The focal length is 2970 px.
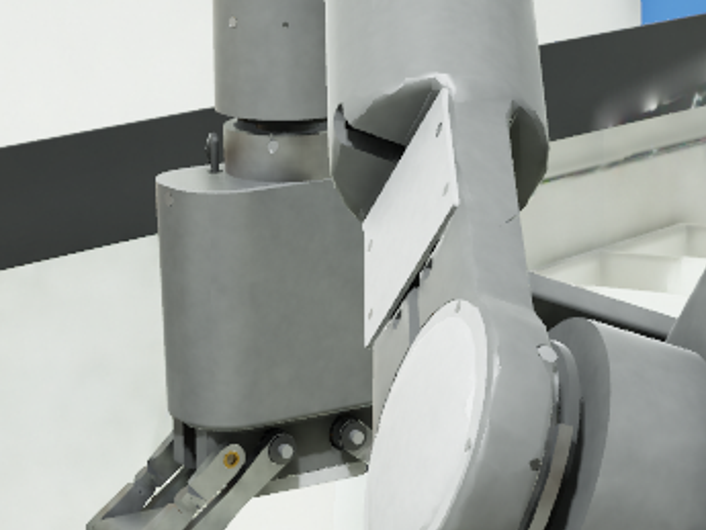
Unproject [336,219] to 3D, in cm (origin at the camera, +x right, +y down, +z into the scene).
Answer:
(-0.5, -1.5, 97.3)

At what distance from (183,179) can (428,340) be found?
266mm

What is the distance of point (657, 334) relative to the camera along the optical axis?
75.7cm

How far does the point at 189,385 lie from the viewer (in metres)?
0.971

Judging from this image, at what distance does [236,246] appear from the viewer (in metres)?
0.955

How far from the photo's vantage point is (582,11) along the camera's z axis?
1595mm

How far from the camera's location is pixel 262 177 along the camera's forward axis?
965 millimetres

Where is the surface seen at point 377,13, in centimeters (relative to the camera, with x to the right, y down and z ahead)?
(0.7, -6.8, 80.2)

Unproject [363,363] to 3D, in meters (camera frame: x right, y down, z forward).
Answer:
(0.003, 0.033, 0.992)

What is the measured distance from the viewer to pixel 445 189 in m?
0.748

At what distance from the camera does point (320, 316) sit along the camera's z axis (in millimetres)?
978

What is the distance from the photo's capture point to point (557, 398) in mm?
694

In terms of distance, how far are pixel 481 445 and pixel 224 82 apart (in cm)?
31.0

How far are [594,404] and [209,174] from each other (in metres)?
0.303

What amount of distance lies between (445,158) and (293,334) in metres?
0.228

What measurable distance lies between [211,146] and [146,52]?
0.352 meters

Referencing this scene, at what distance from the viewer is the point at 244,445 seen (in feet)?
3.225
